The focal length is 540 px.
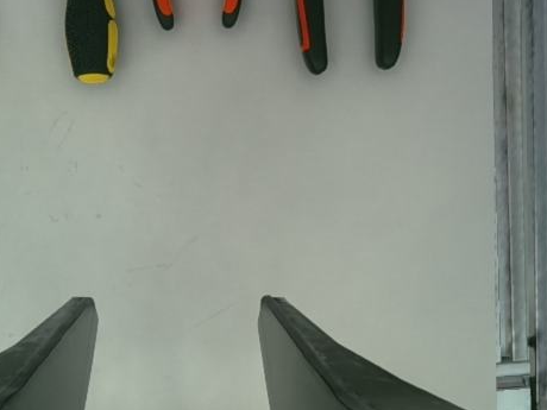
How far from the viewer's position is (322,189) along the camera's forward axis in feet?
1.18

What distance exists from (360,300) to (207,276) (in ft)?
0.34

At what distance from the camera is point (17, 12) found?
320mm

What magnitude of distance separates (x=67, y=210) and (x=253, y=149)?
0.415 ft

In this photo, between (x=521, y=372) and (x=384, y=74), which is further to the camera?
(x=521, y=372)

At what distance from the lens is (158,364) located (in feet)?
1.16

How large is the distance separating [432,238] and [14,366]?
0.32 meters

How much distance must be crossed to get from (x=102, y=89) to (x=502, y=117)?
270 mm

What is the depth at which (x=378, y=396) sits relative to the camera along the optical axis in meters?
0.09

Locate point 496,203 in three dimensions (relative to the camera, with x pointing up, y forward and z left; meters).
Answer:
(0.001, 0.392, -0.149)

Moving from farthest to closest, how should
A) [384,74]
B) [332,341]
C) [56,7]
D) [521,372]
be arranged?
[521,372]
[384,74]
[56,7]
[332,341]

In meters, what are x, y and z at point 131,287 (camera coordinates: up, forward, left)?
(-0.054, 0.345, 0.093)

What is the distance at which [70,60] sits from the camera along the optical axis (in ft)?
1.00

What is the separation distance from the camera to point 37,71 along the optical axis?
1.066 feet

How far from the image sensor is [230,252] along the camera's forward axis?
0.35m

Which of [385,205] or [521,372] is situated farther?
[521,372]

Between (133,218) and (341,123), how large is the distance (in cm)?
14.7

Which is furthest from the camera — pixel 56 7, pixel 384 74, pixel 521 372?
pixel 521 372

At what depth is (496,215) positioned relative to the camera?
39.2 centimetres

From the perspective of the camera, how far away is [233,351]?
35.9 centimetres

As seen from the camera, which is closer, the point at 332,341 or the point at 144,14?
the point at 332,341

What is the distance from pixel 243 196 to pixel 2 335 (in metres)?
0.18

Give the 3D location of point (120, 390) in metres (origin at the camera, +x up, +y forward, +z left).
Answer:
(-0.123, 0.350, 0.101)
